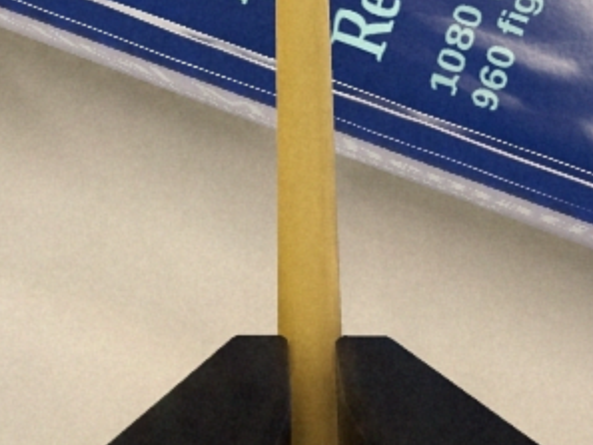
At what distance from the camera does the wooden chopsticks at (298,64) appear, in mm? Just the number.
119
Estimate depth: the spot at pixel (356,142). [mm] Just the number.
230
Does the spot at pixel (310,46) lie farther from the camera than the spot at pixel (346,148)?
No
Pick the farther one: the spot at pixel (284,392) or the spot at pixel (320,94).
spot at pixel (320,94)
Give the depth of the spot at pixel (180,84) relative to the camera. [mm] Just the number.
246
